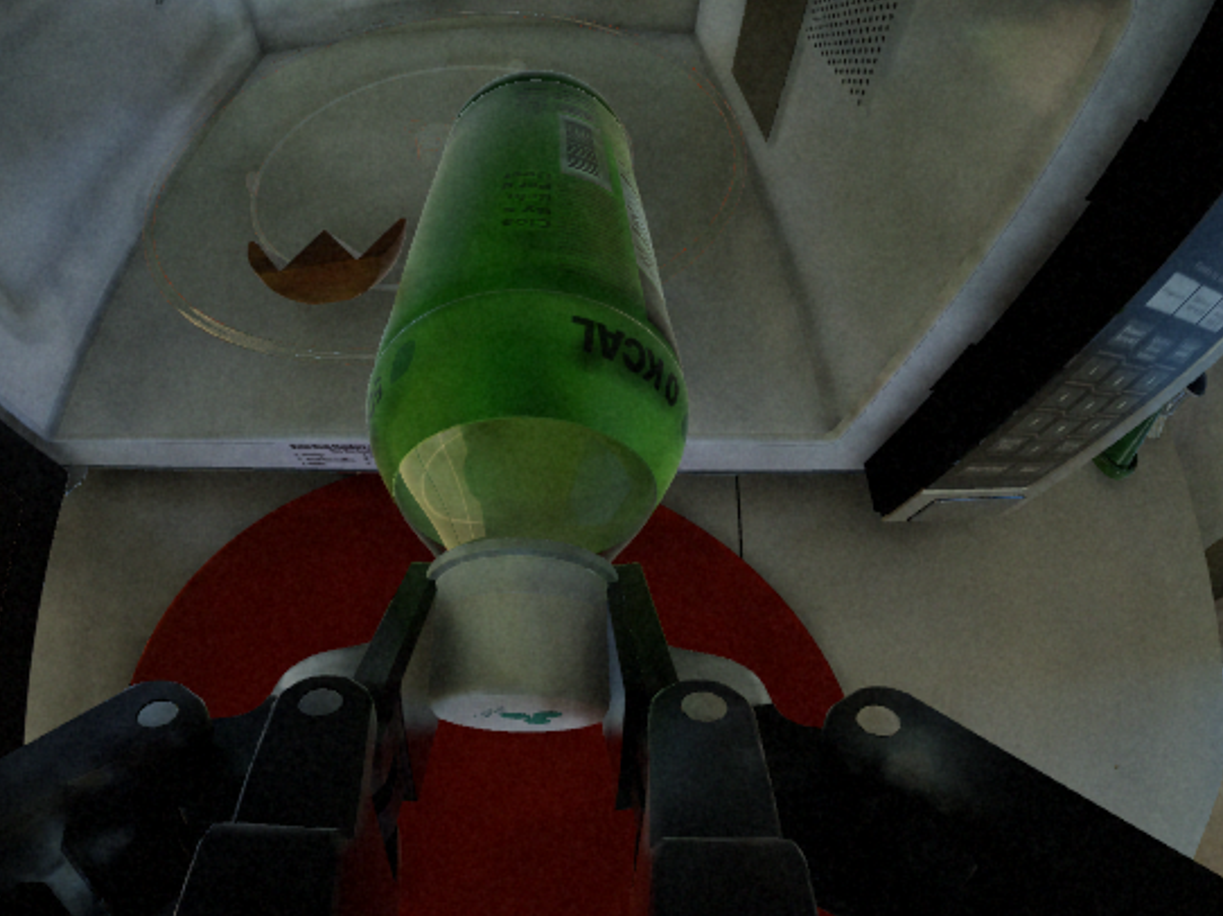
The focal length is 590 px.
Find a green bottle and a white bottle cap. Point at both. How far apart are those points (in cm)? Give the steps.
Green bottle: pixel (567, 380), depth ~ 9.1 cm
White bottle cap: pixel (524, 675), depth ~ 7.5 cm
Difference in the image plane ~ 4.1 cm
Depth difference = 9.1 - 7.5 = 1.6 cm
Total distance = sqrt(difference in the image plane**2 + depth difference**2) = sqrt(4.1**2 + 1.6**2) = 4.4 cm
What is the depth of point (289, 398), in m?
0.252
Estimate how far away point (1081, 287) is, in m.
0.116
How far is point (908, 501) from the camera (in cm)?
22.6
